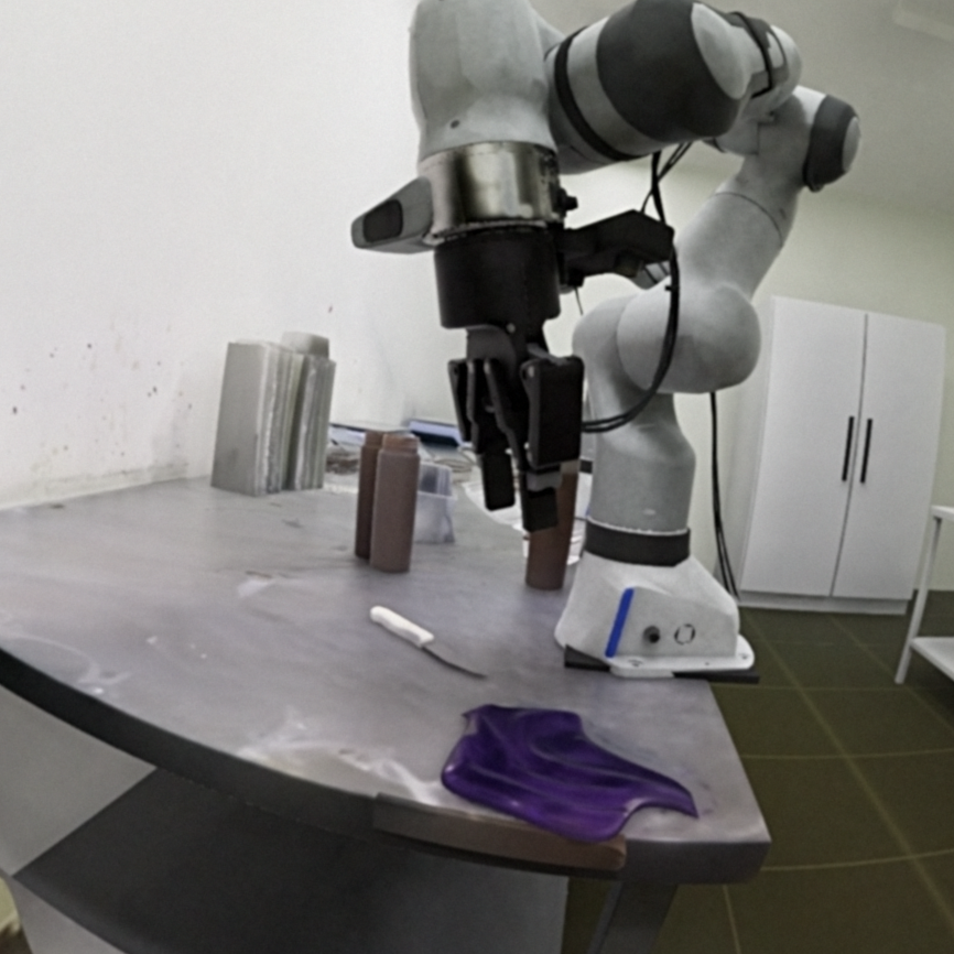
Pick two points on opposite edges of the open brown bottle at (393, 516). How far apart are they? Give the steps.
Real span ≈ 19.1 cm
Edges: (389, 573), (401, 435)
Span in the image = √((401 − 389)² + (573 − 435)²) = 139 px
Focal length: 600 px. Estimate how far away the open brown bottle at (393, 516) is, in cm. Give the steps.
Depth = focal length × real span / span in the image = 600 × 19.1 / 139 = 82.4 cm
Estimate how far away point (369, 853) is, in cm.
94.6
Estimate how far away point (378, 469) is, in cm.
80.6
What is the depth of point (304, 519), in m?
1.047
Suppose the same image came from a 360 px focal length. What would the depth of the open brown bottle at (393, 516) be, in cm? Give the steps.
Depth = focal length × real span / span in the image = 360 × 19.1 / 139 = 49.5 cm
